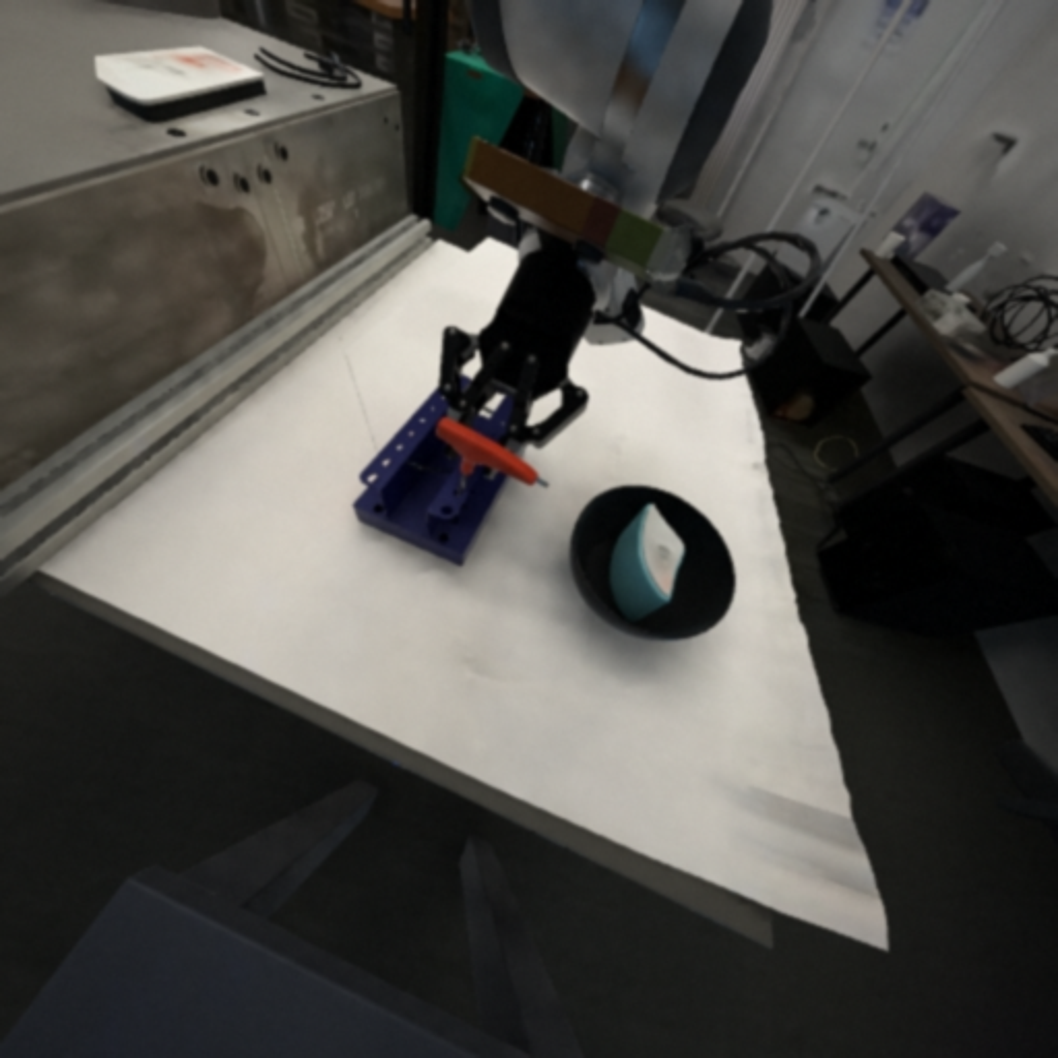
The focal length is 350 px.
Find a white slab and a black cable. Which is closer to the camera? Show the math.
White slab: pixel (213, 79), depth ≈ 37.6 cm
Black cable: pixel (323, 63), depth ≈ 51.5 cm
Comparison: 37.6 < 51.5
Closer: white slab
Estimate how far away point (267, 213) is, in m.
0.42
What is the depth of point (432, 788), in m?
0.93
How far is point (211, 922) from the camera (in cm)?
24.2
